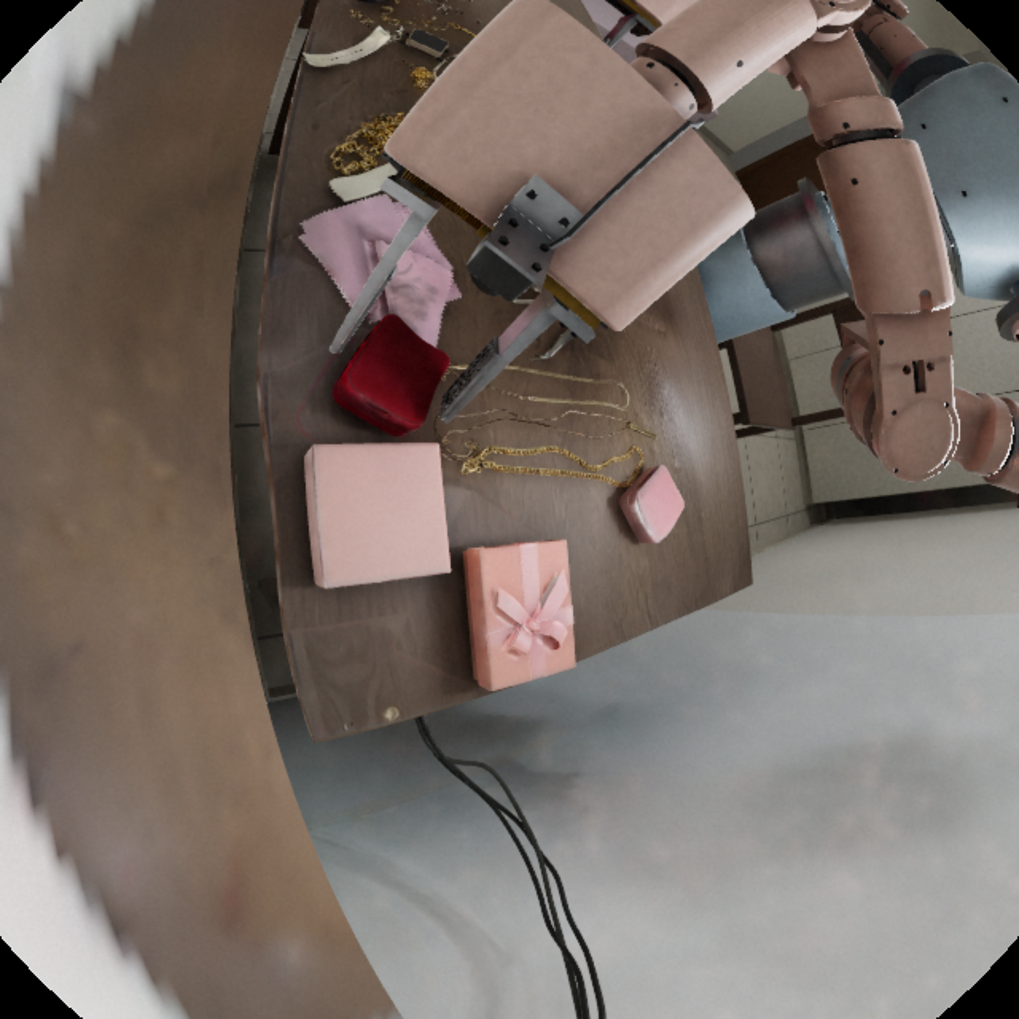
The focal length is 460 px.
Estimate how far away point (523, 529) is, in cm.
32.4
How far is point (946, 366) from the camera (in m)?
0.175
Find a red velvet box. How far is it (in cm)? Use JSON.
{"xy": [408, 386], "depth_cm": 24.8}
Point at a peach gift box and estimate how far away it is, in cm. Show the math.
Position in the image: (521, 604)
Edges: (516, 543), (528, 681)
Apparent size = sqrt((528 - 516)^2 + (681 - 543)^2) = 139 px
Actual size ≈ 9.1 cm
Depth = focal length * actual size / apparent size = 460 * 9.1 / 139 = 30.1 cm
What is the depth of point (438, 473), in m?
0.256
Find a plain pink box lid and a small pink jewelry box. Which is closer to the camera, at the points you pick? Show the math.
Plain pink box lid: pixel (354, 527), depth ≈ 22.6 cm
Small pink jewelry box: pixel (647, 502), depth ≈ 36.8 cm
Depths: 22.6 < 36.8
Closer: plain pink box lid
